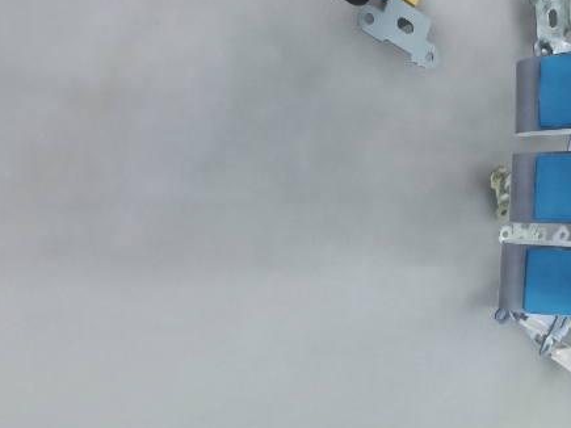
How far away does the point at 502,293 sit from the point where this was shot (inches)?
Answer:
4.8 in
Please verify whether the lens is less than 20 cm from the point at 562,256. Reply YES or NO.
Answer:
YES
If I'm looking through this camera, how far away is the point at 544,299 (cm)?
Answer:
11.0 cm
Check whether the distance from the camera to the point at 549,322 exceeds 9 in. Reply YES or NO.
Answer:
NO
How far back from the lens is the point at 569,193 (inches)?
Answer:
4.3 in
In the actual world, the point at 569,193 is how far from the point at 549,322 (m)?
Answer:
0.081 m
